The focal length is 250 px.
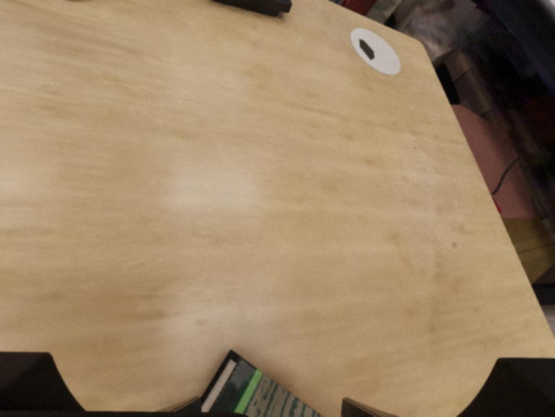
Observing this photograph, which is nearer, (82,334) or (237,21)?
(82,334)

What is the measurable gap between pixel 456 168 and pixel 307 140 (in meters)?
0.25

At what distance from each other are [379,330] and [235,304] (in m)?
0.13

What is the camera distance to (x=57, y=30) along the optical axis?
0.683 ft

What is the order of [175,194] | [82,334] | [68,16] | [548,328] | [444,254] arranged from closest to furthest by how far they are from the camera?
[82,334]
[175,194]
[68,16]
[444,254]
[548,328]

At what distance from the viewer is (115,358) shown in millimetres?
145

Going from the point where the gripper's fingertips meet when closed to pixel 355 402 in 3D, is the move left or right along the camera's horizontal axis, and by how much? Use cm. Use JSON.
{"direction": "right", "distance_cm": 3.9}

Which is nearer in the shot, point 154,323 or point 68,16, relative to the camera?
point 154,323

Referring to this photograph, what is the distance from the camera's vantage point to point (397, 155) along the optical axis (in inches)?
12.61

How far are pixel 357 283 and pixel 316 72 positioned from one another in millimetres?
262

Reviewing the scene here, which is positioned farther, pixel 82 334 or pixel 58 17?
pixel 58 17

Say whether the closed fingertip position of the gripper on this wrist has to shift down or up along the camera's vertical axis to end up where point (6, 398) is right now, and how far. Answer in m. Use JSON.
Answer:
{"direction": "up", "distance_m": 0.074}

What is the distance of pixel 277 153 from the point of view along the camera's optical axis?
24.8cm

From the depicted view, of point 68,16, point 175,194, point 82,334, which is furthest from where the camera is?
point 68,16

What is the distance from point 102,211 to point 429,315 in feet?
0.97

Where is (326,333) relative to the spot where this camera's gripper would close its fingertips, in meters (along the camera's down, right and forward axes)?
(-0.005, 0.042, 0.065)

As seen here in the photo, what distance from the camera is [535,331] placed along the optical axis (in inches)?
11.51

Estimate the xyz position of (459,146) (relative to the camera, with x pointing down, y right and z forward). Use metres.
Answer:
(-0.096, 0.283, 0.389)

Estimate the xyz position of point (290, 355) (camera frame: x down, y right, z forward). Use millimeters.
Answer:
(106, 9, 182)

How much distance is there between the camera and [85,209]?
0.549 ft

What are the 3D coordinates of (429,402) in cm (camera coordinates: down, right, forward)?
(16.2, 12.7, 20.8)

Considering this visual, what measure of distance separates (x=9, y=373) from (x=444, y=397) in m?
0.29

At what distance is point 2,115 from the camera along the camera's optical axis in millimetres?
170

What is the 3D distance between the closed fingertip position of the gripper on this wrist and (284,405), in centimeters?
1.2

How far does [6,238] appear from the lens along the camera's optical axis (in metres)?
0.15

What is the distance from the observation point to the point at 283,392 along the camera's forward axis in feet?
0.47

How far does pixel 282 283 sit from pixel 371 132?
22.7cm
